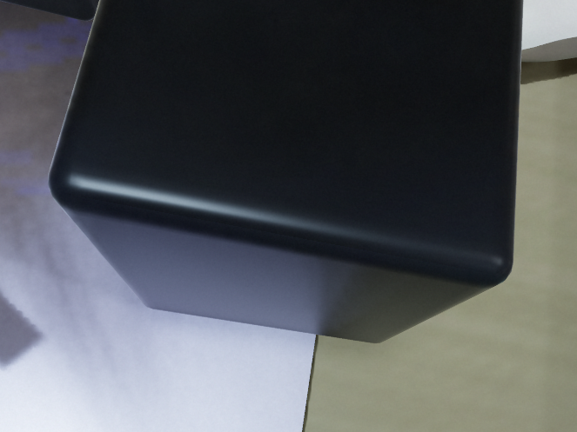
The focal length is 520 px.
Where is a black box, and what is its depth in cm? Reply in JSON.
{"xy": [378, 132], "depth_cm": 11.6}
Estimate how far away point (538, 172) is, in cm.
27.0
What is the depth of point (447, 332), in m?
0.240
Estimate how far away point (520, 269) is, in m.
0.255
